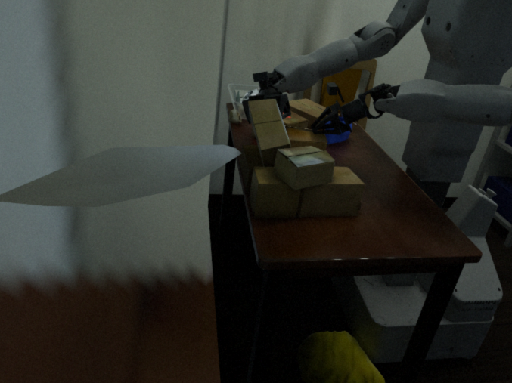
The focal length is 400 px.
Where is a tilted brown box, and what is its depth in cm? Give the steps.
Location: (266, 132)
Endpoints: (255, 135), (285, 127)
Size in the image = √((285 − 255)² + (135 − 127)²) = 31 px
Physical size ≈ 7.8 cm
Distance from the camera = focal length × physical size / size in the image = 400 × 7.8 / 31 = 100.6 cm
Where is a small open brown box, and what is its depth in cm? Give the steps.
Location: (291, 168)
Endpoints: (273, 170), (334, 164)
Size in the image = √((334 − 273)² + (170 − 164)²) = 61 px
Physical size ≈ 14.8 cm
Distance from the camera = focal length × physical size / size in the image = 400 × 14.8 / 61 = 97.0 cm
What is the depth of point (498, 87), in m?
0.984
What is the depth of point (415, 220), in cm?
104.4
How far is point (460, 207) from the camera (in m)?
1.529
